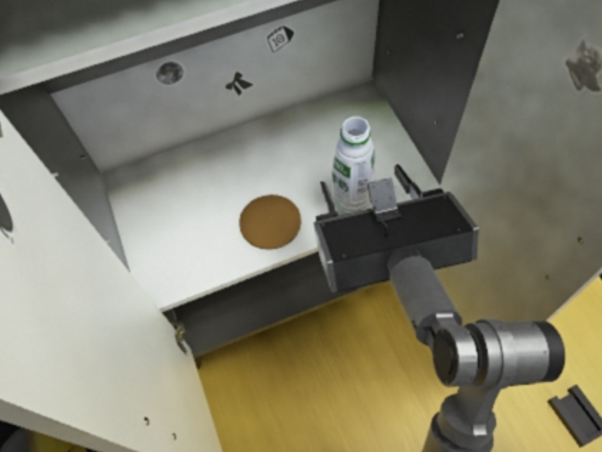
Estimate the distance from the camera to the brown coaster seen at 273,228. 0.834m
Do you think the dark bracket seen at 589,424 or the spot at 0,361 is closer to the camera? the spot at 0,361
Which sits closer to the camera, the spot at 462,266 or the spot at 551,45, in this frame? the spot at 551,45
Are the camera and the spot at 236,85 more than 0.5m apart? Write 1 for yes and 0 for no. 1
